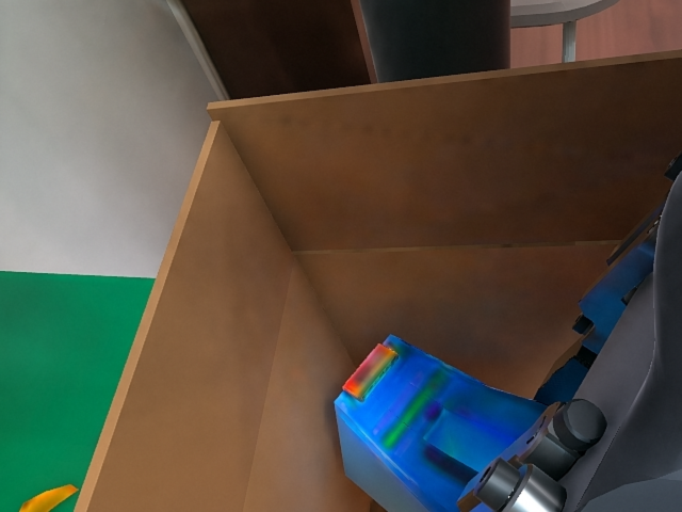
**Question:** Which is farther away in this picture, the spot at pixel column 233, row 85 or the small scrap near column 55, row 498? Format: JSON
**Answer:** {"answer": "spot at pixel column 233, row 85"}

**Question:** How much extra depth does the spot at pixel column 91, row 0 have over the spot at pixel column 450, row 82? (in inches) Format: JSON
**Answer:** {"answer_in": 31.2}

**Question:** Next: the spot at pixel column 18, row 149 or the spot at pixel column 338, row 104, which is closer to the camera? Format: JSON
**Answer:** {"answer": "spot at pixel column 338, row 104"}

